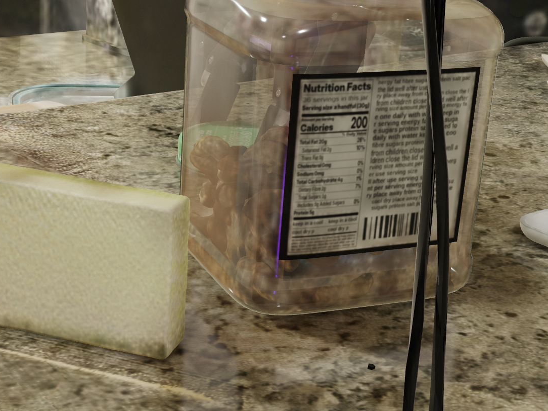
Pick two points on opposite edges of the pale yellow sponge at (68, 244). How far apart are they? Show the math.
Physical size ≈ 7.0 cm
Opposite edges: (52, 336), (80, 176)
Apparent size = √((80 − 52)² + (336 − 176)²) = 162 px
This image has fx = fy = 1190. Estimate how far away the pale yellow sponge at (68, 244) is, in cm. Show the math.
Depth = focal length × physical size ÷ apparent size = 1190 × 7.0 ÷ 162 = 51.4 cm
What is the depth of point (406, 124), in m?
0.53
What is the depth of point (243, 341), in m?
0.52
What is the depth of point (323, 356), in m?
0.52
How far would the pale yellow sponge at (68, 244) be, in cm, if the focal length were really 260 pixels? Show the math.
Depth = focal length × physical size ÷ apparent size = 260 × 7.0 ÷ 162 = 11.2 cm
